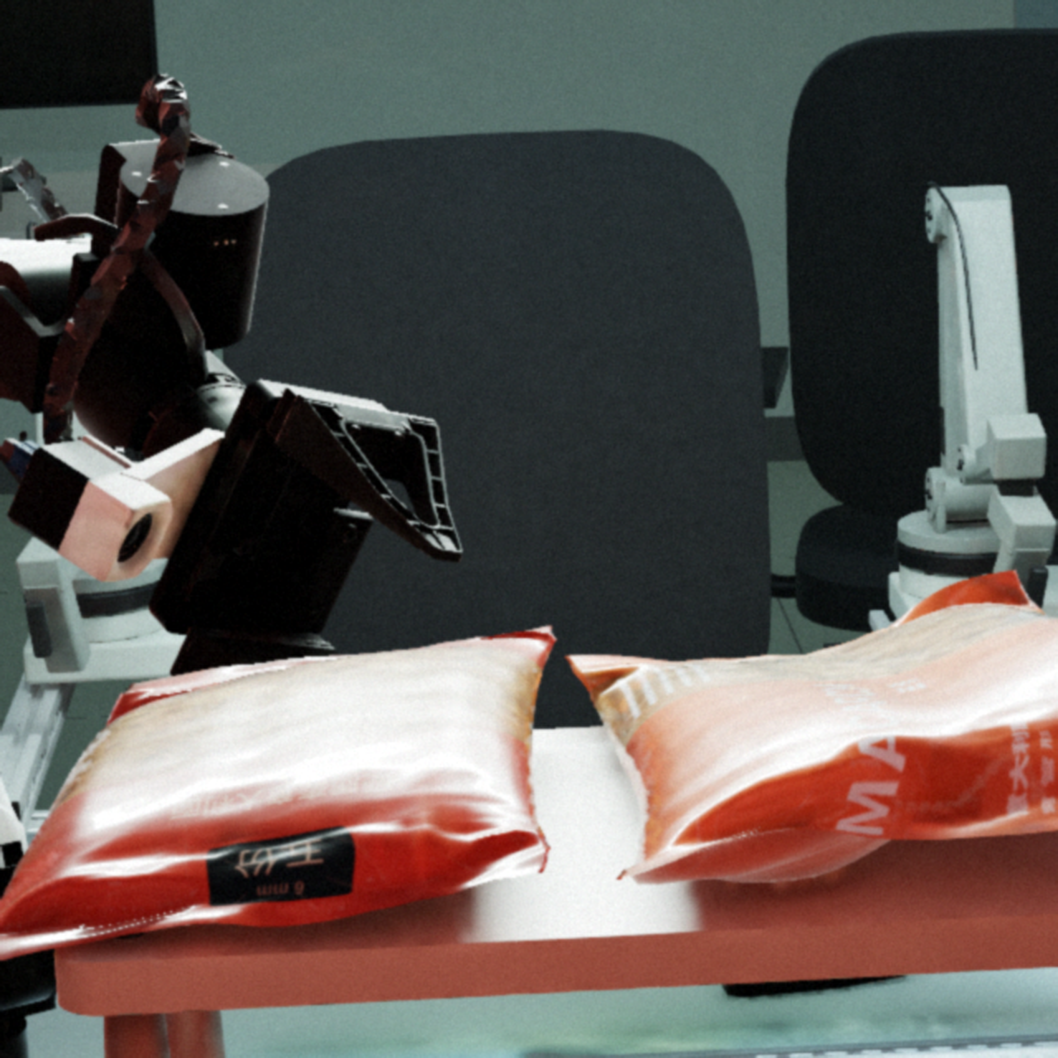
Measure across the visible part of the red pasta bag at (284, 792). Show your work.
True size ≈ 14.2 cm
Endpoints: (43, 823), (531, 761)
Size in the image = √((531 − 43)² + (823 − 761)²) = 492 px
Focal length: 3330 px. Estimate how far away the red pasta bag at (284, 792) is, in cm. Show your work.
Depth = focal length × true size ÷ size in the image = 3330 × 14.2 ÷ 492 = 96.1 cm
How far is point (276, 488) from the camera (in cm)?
122.2
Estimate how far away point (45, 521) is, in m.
1.167
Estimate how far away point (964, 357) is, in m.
2.227
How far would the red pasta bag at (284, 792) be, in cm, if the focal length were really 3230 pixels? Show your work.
Depth = focal length × true size ÷ size in the image = 3230 × 14.2 ÷ 492 = 93.2 cm
